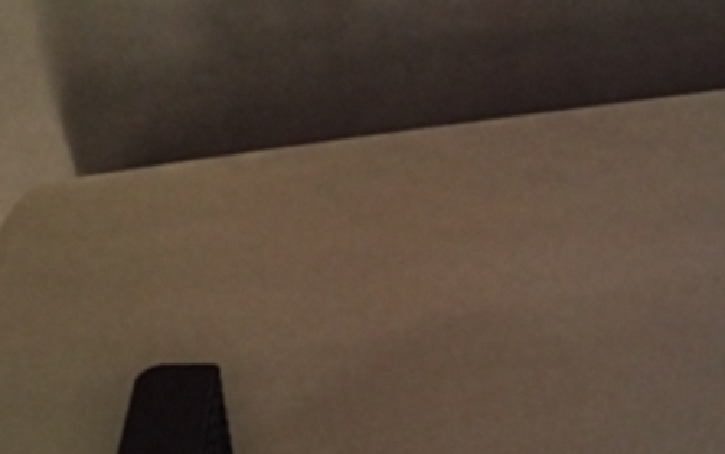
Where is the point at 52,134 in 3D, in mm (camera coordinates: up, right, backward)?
(13, -44, -212)

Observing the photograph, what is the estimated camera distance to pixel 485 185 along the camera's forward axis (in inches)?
6.70

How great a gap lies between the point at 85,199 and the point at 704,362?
0.079m

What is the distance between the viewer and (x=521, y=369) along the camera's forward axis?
15.3 centimetres

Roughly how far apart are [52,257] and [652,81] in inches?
3.55

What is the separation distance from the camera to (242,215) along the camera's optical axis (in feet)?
0.564

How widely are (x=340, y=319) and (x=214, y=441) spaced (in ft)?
0.093

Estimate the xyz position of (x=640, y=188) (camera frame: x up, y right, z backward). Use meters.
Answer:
(0.005, 0.032, -0.166)

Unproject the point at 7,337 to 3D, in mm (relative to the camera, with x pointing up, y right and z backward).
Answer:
(-12, -38, -161)

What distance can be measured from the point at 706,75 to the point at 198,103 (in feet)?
0.239

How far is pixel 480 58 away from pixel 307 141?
0.104ft

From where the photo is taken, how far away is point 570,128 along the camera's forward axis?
180 millimetres

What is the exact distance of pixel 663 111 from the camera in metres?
0.181

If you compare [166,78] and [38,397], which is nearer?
[38,397]

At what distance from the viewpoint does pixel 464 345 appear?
0.155 m

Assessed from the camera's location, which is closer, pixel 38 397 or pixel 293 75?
pixel 38 397

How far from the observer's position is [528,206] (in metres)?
0.166

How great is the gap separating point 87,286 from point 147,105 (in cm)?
4.8

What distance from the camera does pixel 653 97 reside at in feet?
0.699

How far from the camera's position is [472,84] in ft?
0.679
